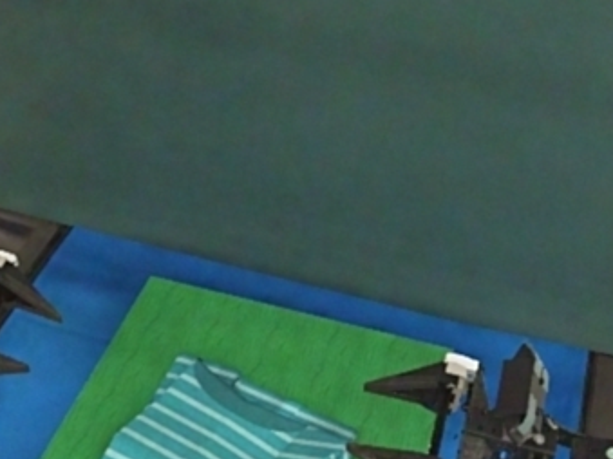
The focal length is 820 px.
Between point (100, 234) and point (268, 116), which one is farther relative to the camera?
point (100, 234)

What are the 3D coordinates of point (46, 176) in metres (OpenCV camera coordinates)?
(-0.408, -0.081, 1.333)

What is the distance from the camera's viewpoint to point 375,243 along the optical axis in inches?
46.94

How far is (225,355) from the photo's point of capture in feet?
3.528

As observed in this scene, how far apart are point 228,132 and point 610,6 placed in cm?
52.4

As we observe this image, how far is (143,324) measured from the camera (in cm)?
111.5

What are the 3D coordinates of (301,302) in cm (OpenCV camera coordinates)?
(-0.8, 11.4, 125.8)

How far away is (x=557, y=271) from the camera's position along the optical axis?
43.69 inches

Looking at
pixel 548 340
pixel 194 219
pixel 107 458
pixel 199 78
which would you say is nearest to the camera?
pixel 107 458

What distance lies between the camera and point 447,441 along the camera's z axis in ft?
3.543

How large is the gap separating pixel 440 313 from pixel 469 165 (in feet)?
0.906

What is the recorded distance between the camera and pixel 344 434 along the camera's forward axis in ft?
3.218

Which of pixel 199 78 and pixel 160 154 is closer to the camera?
pixel 199 78

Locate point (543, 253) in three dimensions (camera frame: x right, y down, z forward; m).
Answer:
(0.324, 0.033, 1.097)

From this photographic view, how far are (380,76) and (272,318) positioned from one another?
35.5cm

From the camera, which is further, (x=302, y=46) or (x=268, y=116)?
(x=268, y=116)

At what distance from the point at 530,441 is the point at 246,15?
59.6cm

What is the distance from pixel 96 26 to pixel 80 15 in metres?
0.023

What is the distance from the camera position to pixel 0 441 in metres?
1.101

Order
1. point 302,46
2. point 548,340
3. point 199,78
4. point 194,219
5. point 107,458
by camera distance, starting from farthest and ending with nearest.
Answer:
point 194,219
point 548,340
point 199,78
point 302,46
point 107,458

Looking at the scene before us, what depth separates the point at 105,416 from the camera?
101.5 cm

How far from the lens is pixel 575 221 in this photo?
1041 mm

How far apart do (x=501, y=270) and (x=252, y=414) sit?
412 millimetres
